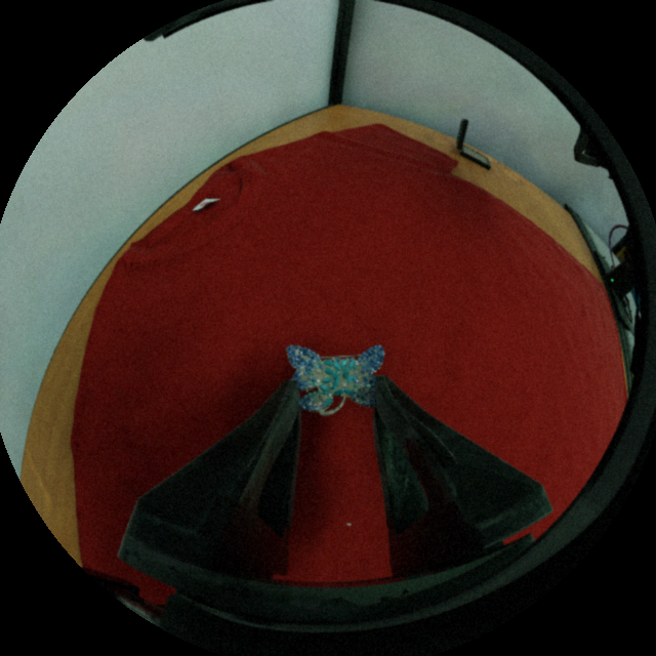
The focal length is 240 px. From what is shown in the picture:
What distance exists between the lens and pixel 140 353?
0.125m

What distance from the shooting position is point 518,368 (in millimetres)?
140

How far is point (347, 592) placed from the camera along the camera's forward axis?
0.053 ft

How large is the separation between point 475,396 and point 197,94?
43.7 cm

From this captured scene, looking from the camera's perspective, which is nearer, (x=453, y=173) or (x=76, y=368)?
(x=76, y=368)

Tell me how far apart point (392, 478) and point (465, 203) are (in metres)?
0.299

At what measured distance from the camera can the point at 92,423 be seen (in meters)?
0.098

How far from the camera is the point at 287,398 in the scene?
7.4 cm

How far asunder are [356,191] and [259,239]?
0.113 m

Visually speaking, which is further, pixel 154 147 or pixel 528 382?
pixel 154 147

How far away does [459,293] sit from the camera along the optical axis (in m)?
0.165

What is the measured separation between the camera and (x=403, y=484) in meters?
0.069

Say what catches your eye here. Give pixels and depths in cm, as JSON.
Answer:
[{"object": "brooch", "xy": [350, 375], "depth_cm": 9.2}]

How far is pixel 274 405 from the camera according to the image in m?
0.069

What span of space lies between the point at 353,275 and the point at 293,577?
0.645ft

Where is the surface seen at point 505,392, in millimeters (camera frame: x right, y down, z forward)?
(127, 46, 132)

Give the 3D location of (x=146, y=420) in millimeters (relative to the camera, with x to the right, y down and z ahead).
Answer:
(-111, 56, 107)

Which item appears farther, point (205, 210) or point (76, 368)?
point (205, 210)
